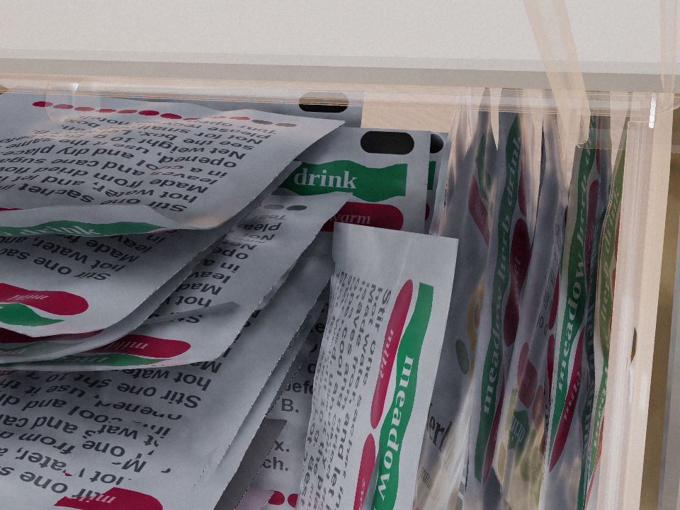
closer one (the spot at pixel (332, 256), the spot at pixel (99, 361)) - The spot at pixel (99, 361).
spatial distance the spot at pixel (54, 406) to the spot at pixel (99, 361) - 22 millimetres.
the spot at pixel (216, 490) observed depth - 138 millimetres.
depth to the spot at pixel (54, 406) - 151 millimetres.
